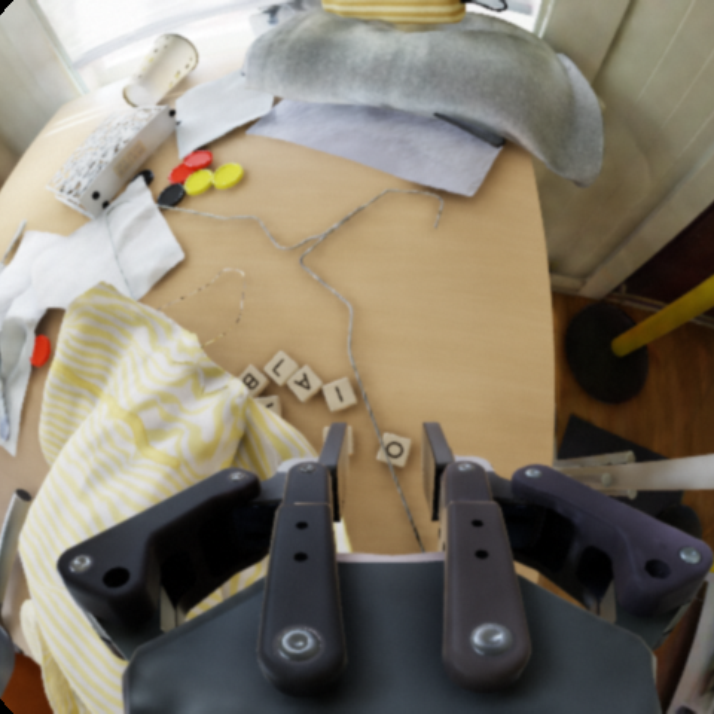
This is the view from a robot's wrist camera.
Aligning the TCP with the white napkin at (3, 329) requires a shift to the left.
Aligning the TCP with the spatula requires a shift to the left.
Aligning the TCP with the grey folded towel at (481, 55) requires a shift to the right.
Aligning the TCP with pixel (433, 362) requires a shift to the right.
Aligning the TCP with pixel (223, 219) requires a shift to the left.
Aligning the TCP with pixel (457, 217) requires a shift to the right.
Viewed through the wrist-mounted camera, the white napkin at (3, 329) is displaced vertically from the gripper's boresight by 5 centimeters up.
